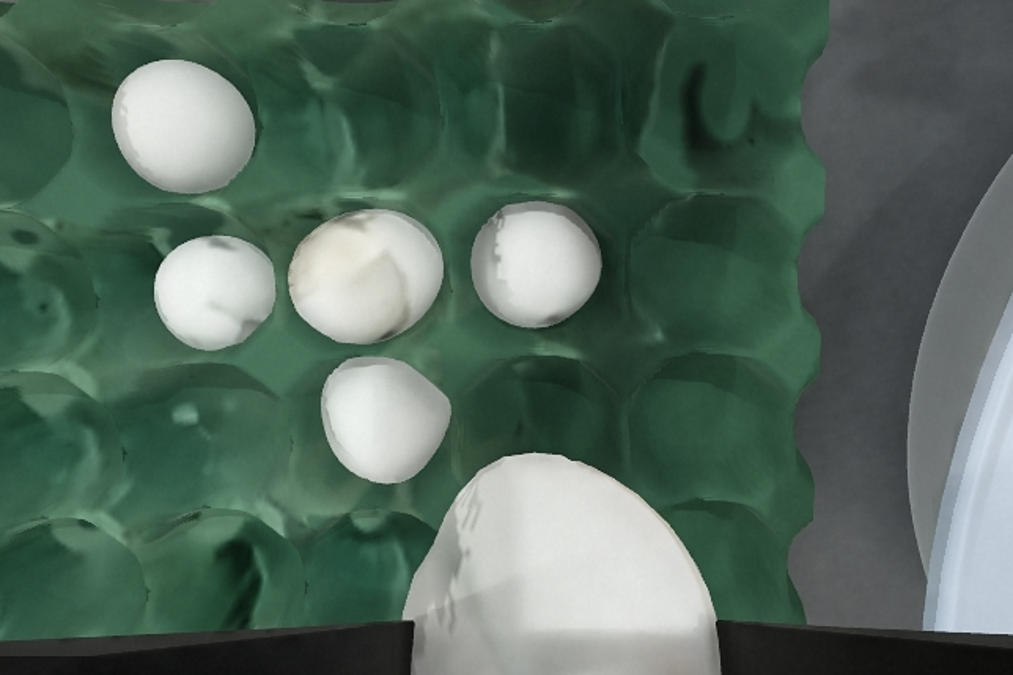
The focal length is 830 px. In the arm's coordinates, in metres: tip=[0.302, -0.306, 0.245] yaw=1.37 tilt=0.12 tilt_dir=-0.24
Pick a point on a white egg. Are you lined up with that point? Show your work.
White egg: at (537, 271)
Going straight down, the gripper lands at: (556, 371)
Offset right in the image: about -0.006 m
Offset up in the image: about 0.038 m
Image right, in the arm's axes = (cos(yaw), sin(yaw)) = (cos(1.37), sin(1.37)) = (0.199, 0.980)
Image up, in the arm's axes = (-sin(yaw), cos(yaw)) = (-0.980, 0.199)
Move = offset right * image right + offset up * image up = -0.006 * (0.199, 0.980) + 0.038 * (-0.980, 0.199) = (-0.038, 0.002) m
Target = tip + move = (0.302, -0.306) + (-0.038, 0.002) = (0.264, -0.304) m
Distance to move = sqrt((-0.038)^2 + 0.002^2) = 0.038 m
Lined up (within 0.02 m)? 0.038 >= 0.02, so no
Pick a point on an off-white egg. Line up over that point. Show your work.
Off-white egg: at (332, 272)
Going straight down, the gripper lands at: (556, 371)
Offset right in the image: about -0.066 m
Offset up in the image: about 0.038 m
Image right, in the arm's axes = (cos(yaw), sin(yaw)) = (cos(1.37), sin(1.37)) = (0.199, 0.980)
Image up, in the arm's axes = (-sin(yaw), cos(yaw)) = (-0.980, 0.199)
Move = offset right * image right + offset up * image up = -0.066 * (0.199, 0.980) + 0.038 * (-0.980, 0.199) = (-0.050, -0.057) m
Target = tip + move = (0.302, -0.306) + (-0.050, -0.057) = (0.252, -0.363) m
Distance to move = sqrt((-0.050)^2 + (-0.057)^2) = 0.076 m
Lined up before the move (within 0.02 m)? 0.076 >= 0.02, so no
